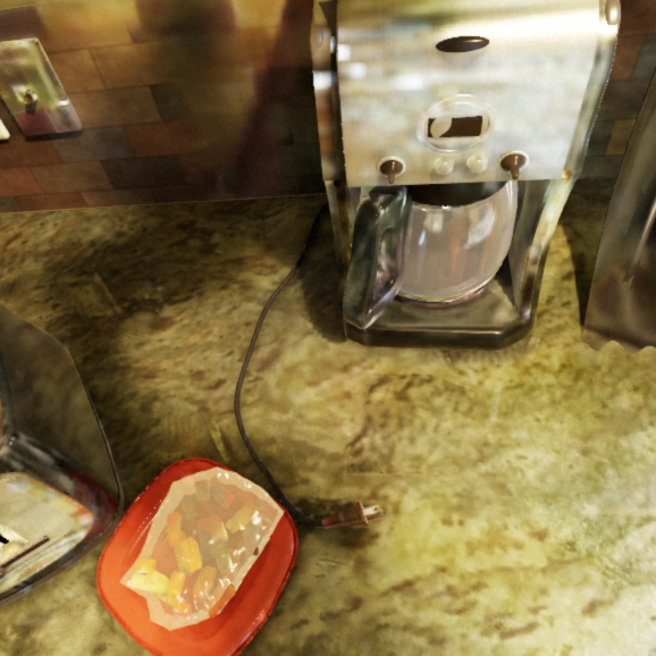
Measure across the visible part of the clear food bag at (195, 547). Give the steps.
True size ≈ 9.6 cm
Opposite edges: (152, 523), (245, 575)
Size in pixels = √((245 − 152)² + (575 − 523)²) = 107 px
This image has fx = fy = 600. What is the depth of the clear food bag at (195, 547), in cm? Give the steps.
Distance = focal length × true size ÷ size in pixels = 600 × 9.6 ÷ 107 = 53.8 cm
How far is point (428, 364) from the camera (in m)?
0.62
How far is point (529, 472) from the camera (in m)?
0.54
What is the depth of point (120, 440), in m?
0.62
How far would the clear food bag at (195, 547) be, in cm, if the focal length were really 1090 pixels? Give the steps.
Distance = focal length × true size ÷ size in pixels = 1090 × 9.6 ÷ 107 = 97.8 cm
